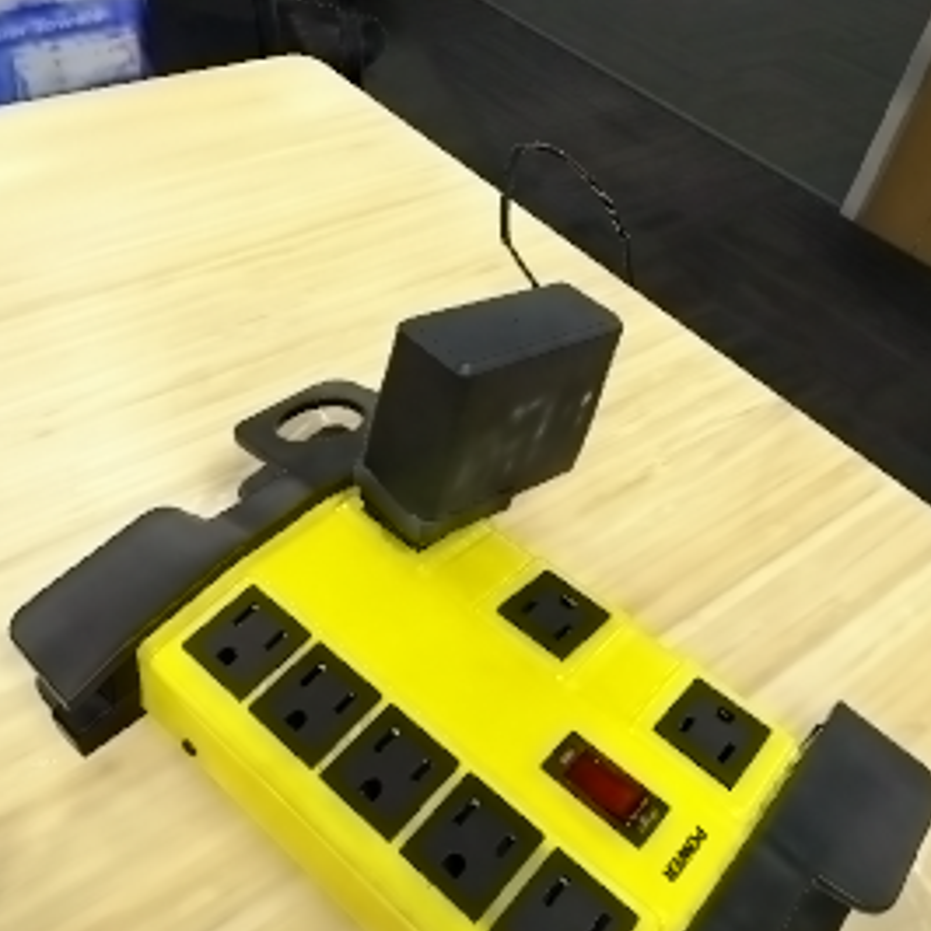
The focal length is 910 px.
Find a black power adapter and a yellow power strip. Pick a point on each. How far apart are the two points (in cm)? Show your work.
Black power adapter: pixel (519, 400), depth ≈ 26.6 cm
Yellow power strip: pixel (362, 642), depth ≈ 26.3 cm
Gap in the image plane ≈ 8.4 cm
Depth gap = 26.6 - 26.3 = 0.3 cm
Distance = sqrt(gap in the image plane^2 + depth gap^2) = sqrt(8.4^2 + 0.3^2) = 8.4 cm
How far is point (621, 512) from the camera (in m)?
0.368
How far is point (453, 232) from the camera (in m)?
0.493
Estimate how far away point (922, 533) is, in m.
0.377
